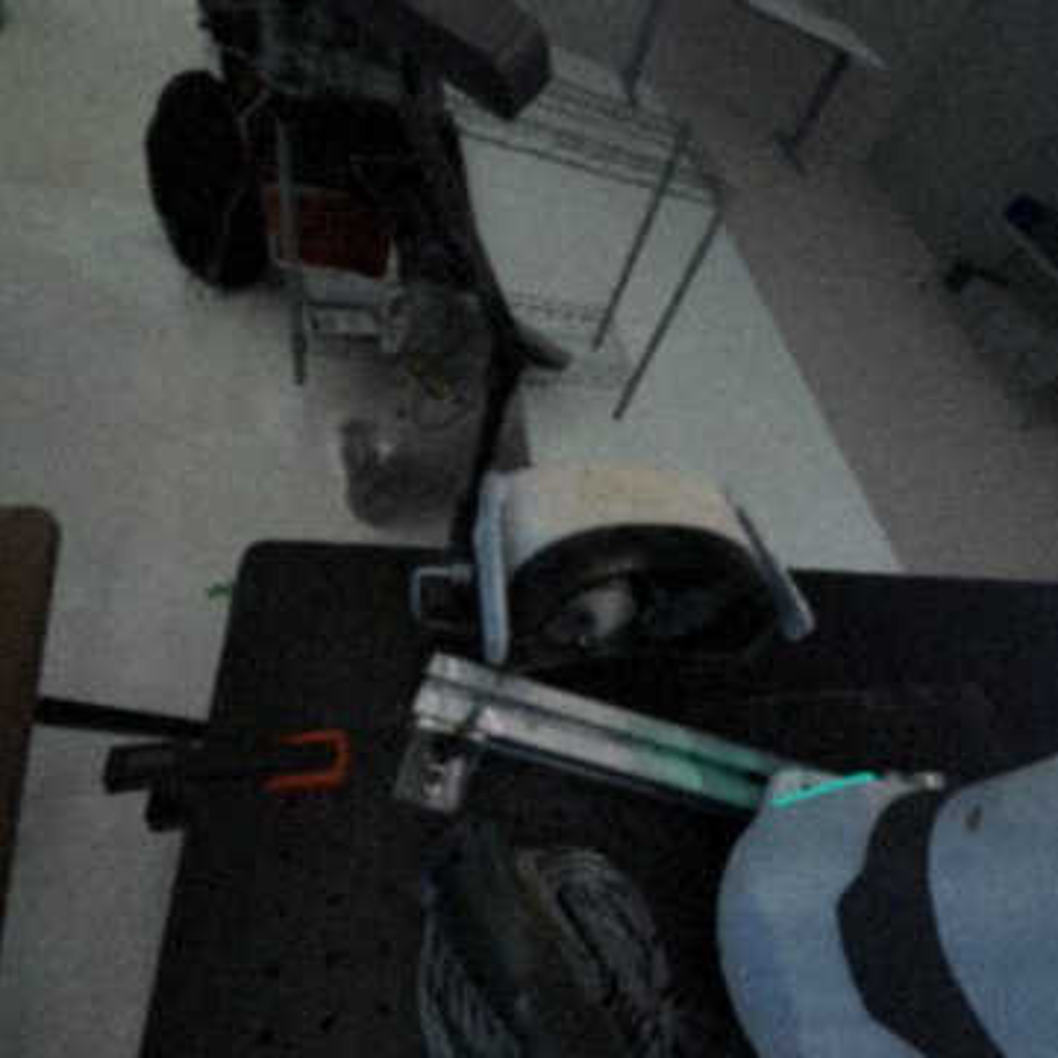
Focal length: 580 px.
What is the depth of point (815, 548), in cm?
184.1
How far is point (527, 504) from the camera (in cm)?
32.0
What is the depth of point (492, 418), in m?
0.346
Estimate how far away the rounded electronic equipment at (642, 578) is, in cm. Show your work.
Real size ≈ 12.6 cm
Opposite edges: (632, 464), (650, 655)
Apparent size = sqrt((650 - 632)^2 + (655 - 464)^2) = 192 px
Distance = focal length * real size / apparent size = 580 * 12.6 / 192 = 38.1 cm
